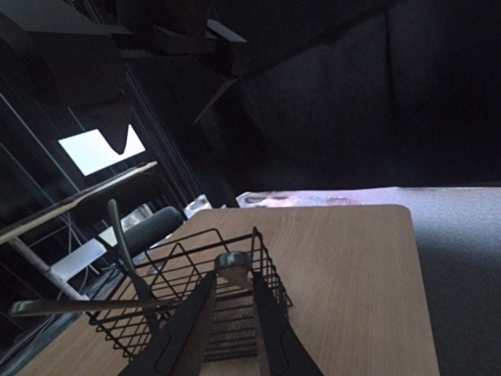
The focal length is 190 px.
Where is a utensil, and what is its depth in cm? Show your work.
Location: (237, 272)
Edge pixels: (215, 272), (249, 270)
Span in pixels = sqrt((249 - 215)^2 + (272 - 270)^2) = 34 px
True span ≈ 1.6 cm
Distance from the camera = focal length * true span / span in pixels = 190 * 1.6 / 34 = 8.9 cm
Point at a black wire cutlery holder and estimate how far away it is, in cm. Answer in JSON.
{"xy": [281, 303], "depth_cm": 22.8}
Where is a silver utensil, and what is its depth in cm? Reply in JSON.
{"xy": [138, 282], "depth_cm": 26.4}
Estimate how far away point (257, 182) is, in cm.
165.0
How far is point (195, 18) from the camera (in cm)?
12.5
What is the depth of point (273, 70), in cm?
109.7
